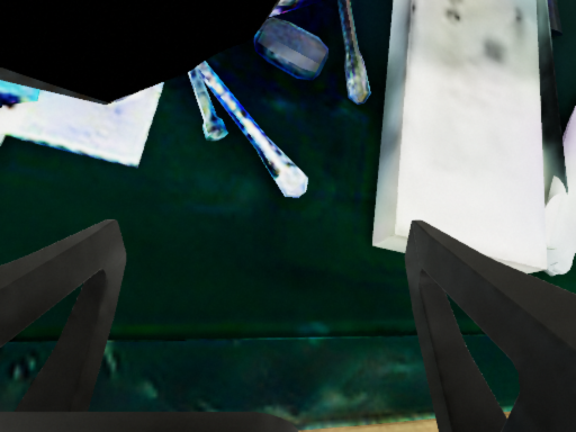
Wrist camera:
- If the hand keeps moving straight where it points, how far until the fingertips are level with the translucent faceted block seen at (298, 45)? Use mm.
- 211 mm.
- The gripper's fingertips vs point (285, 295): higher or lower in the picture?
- Higher.
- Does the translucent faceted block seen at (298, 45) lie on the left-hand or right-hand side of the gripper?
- Right.
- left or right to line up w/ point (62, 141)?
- Left.
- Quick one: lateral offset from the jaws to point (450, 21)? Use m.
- 0.123 m right.
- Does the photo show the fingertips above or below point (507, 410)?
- Above.
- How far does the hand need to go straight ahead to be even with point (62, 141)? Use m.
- 0.137 m.
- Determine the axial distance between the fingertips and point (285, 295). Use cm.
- 9.6 cm.
